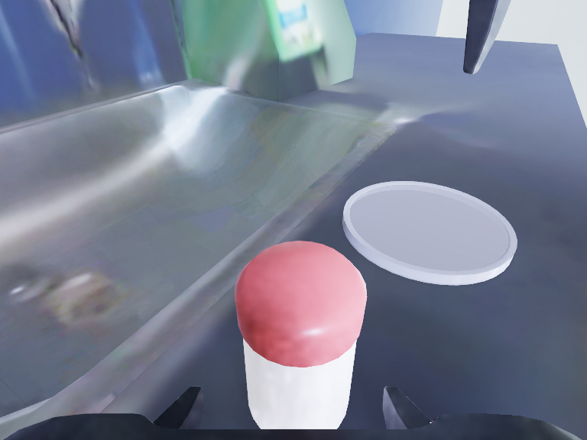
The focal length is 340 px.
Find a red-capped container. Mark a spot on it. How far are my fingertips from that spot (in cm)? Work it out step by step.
Where the fingertips would meet: pixel (293, 398), depth ≈ 12.4 cm
Red-capped container: pixel (297, 283), depth ≈ 10.3 cm
Forward = object depth - fingertip depth = 10.3 - 12.4 = -2.1 cm
Right of the fingertips ≈ 0.1 cm
Down from the fingertips ≈ -4.5 cm
Total distance = √(forward² + right² + down²) = √((-2.1)² + 0.1² + (-4.5)²) = 5.0 cm
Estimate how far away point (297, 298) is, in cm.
9.8
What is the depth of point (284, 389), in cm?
10.9
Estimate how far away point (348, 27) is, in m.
0.60
